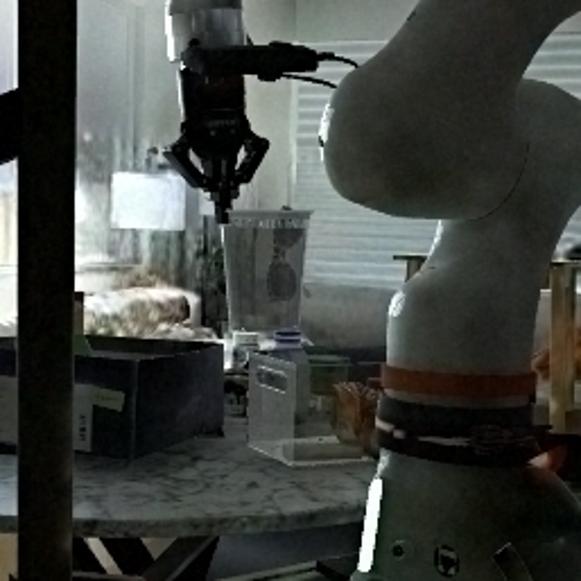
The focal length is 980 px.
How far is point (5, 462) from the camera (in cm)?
115.5
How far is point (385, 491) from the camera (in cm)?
73.9
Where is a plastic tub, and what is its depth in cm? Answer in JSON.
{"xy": [256, 288], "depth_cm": 113.4}
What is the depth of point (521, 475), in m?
0.704
